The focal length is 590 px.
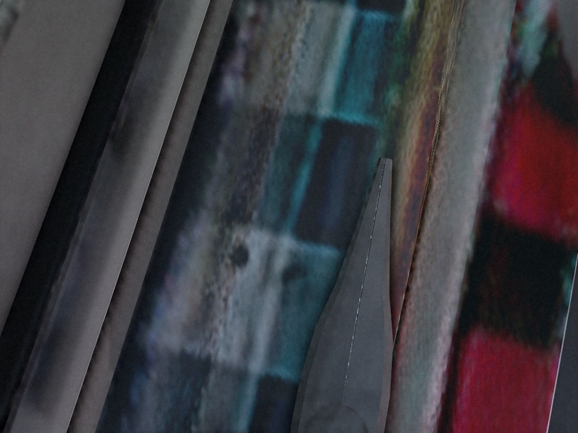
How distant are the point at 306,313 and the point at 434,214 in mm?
33

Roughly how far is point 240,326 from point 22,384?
0.04 m

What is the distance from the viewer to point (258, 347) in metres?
0.12

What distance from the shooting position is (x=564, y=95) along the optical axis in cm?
12.7

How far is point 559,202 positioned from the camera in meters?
0.12

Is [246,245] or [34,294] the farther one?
[246,245]

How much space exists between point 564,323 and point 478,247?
0.02 meters

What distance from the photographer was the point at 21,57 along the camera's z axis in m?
0.09

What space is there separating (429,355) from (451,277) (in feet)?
0.05

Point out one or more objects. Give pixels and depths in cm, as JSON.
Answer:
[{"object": "dark grey needle-nose pliers", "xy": [340, 400], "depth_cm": 10.8}]

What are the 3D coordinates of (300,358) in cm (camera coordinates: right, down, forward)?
(0.2, 2.8, 11.7)

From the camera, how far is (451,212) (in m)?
0.12

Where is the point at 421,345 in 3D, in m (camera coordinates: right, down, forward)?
(0.026, 0.025, 0.114)

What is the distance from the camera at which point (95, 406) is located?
4.80 inches

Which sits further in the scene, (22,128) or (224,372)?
(224,372)

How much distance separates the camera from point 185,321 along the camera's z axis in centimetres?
12.2

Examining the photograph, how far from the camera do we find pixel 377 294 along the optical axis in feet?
0.37
